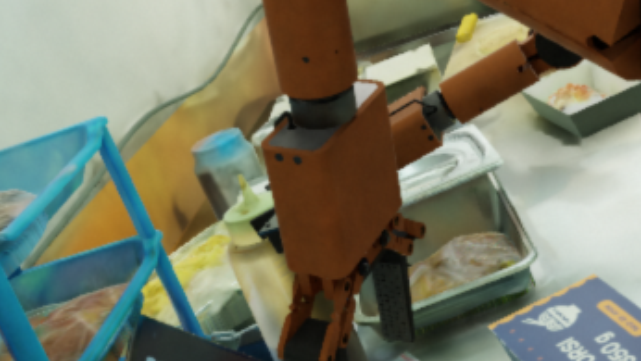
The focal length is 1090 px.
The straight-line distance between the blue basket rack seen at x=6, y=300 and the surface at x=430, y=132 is fifteen inches.
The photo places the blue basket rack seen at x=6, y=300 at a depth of thirty-five inches.
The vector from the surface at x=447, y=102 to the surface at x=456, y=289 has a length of nine inches.
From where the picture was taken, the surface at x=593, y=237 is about forty-six inches away.
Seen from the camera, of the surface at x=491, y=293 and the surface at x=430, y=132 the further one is the surface at x=491, y=293.
